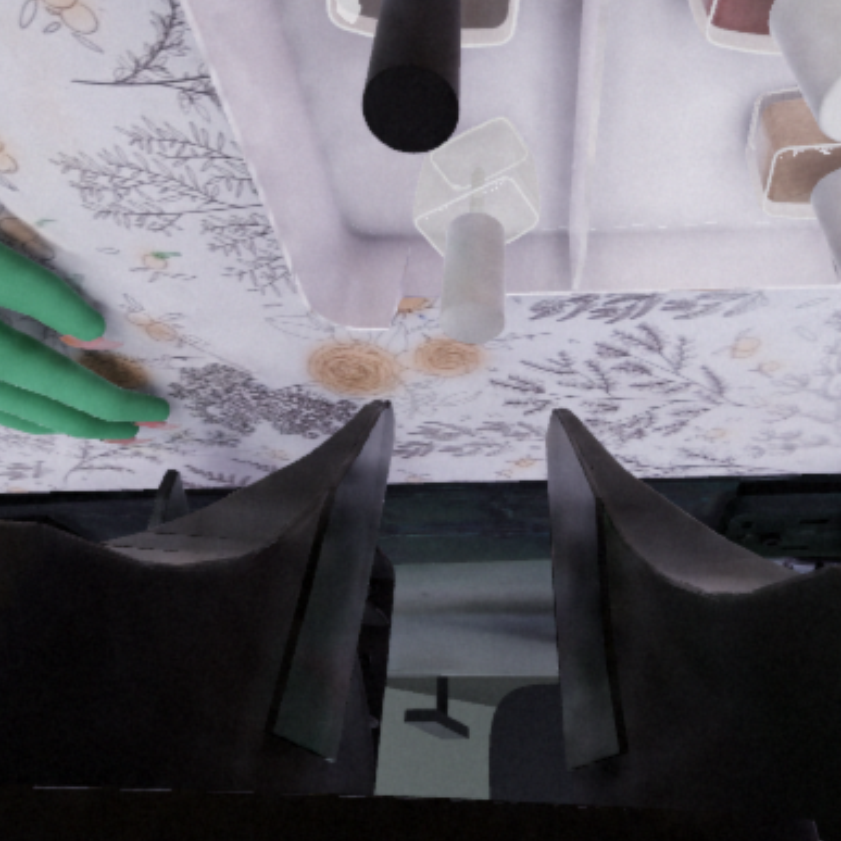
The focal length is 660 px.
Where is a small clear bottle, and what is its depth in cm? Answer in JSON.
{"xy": [507, 194], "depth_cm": 16.6}
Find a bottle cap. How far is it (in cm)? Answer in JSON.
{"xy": [461, 309], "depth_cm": 14.8}
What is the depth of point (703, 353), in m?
0.268
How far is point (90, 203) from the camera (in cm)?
21.4
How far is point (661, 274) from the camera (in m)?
0.205
